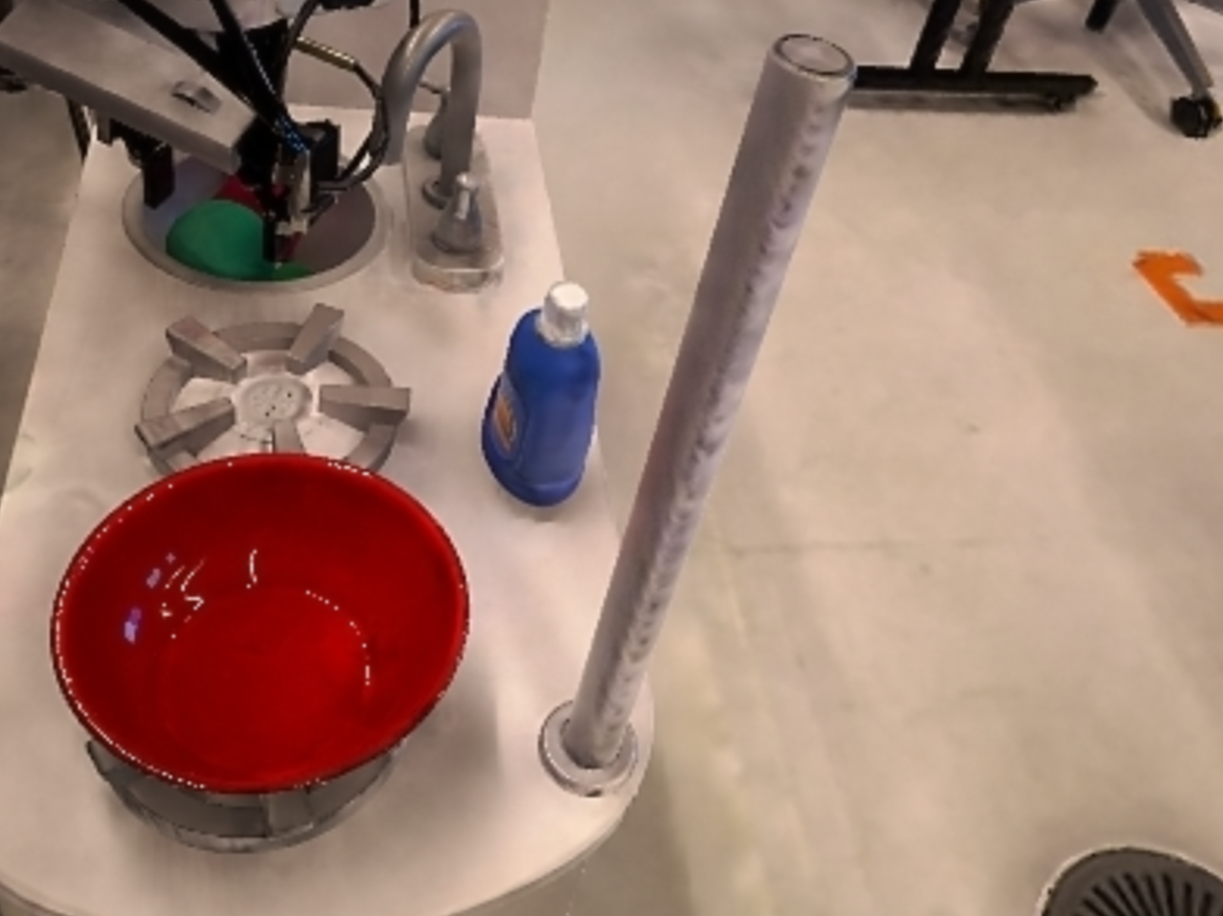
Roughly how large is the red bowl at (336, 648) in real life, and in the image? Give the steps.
Real span ≈ 15.8 cm
Edges: (50, 623), (469, 623)
Span in pixels = 469 - 50 = 419 px
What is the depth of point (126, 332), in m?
0.700
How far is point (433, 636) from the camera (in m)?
0.527
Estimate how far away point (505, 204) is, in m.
0.857
